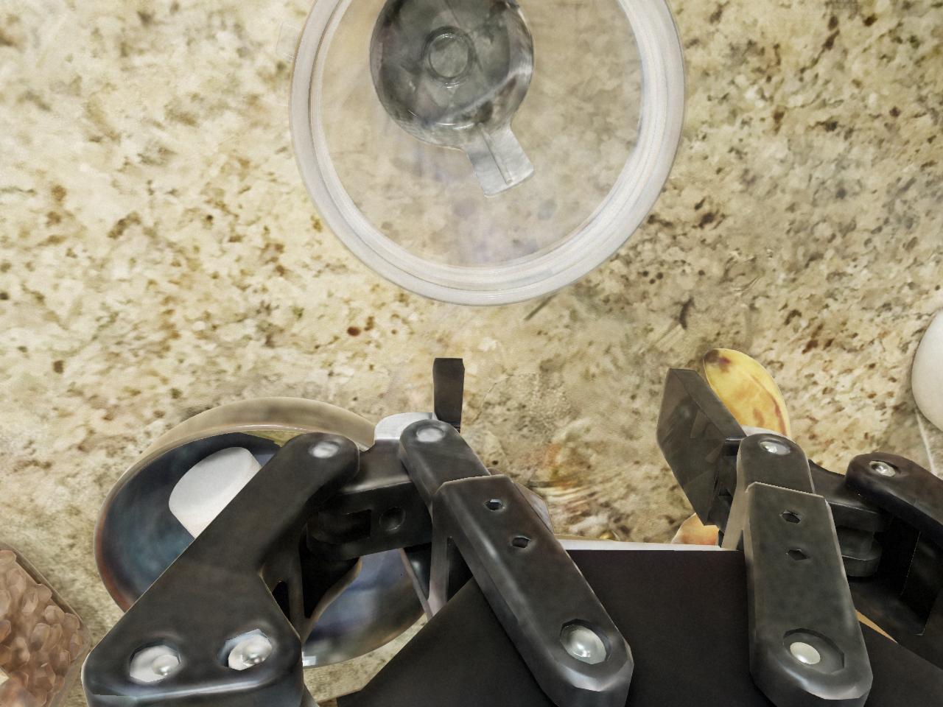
Question: In the wrist-mounted camera's picture, how far above or below the tool's aim does point x=276, y=138 appear? Measure in m. Tell me briefly.
Answer: Shift 0.049 m up to line up.

Question: In the wrist-mounted camera's picture, how far above or below the tool's aim does point x=153, y=526 appear? Measure in m. Tell me briefly.
Answer: Shift 0.165 m down to line up.

Question: Sideways move to line up with point x=929, y=224, please. Measure in m. Tell me briefly.
Answer: Roughly 0.237 m to the right.

